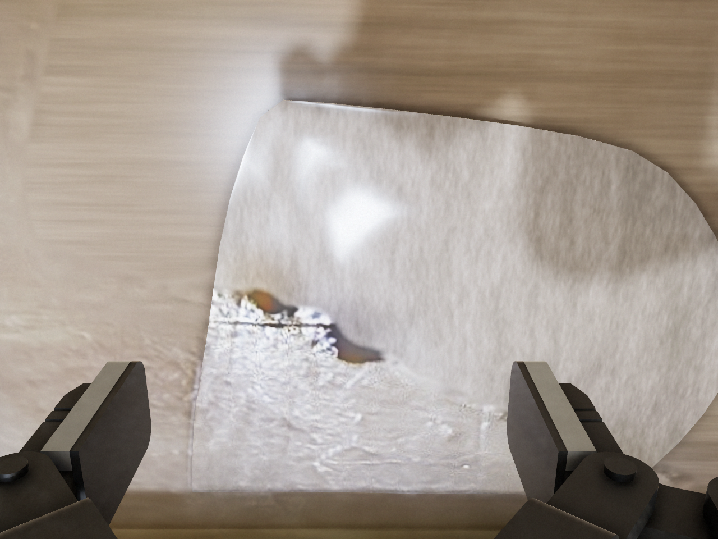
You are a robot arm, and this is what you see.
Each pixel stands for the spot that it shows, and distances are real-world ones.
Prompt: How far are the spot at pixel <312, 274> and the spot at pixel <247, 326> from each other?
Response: 61 mm

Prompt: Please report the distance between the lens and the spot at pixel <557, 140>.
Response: 442 mm

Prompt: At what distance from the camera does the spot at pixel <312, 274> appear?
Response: 464 mm

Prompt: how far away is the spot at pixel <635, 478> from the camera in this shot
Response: 110 mm

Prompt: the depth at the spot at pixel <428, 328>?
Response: 473 mm

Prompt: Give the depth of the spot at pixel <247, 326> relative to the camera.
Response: 479 mm

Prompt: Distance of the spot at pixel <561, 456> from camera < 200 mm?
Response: Yep

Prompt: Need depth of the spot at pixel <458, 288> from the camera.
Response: 467 mm

